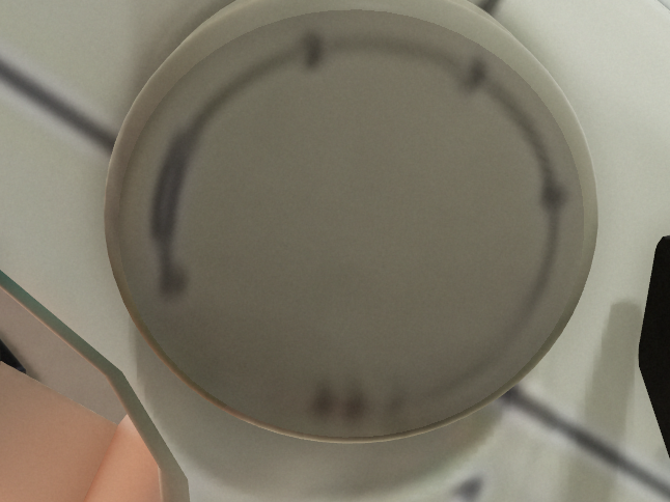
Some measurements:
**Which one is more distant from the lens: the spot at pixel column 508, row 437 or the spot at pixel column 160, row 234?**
spot at pixel column 508, row 437

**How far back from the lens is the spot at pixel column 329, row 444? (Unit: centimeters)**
9.3

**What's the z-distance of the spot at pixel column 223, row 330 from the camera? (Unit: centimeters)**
6.9

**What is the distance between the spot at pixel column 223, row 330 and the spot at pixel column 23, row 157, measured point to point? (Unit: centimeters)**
2.9

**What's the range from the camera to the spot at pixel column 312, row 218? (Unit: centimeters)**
6.4

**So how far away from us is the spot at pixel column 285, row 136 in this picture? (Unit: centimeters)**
6.2

